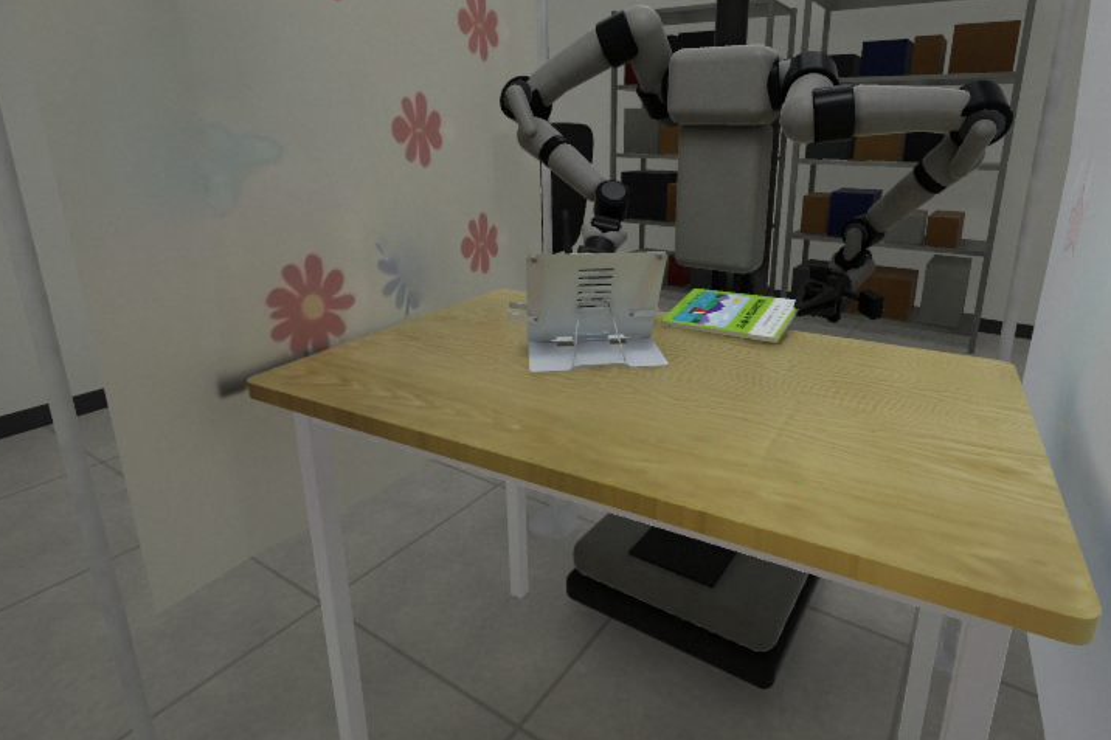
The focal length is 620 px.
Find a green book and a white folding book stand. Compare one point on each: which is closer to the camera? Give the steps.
Green book: pixel (767, 318), depth ≈ 107.0 cm
White folding book stand: pixel (554, 278), depth ≈ 91.2 cm
Depths: 91.2 < 107.0
Closer: white folding book stand
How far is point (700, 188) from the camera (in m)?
1.197
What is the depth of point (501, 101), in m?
1.221
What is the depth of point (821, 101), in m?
0.978
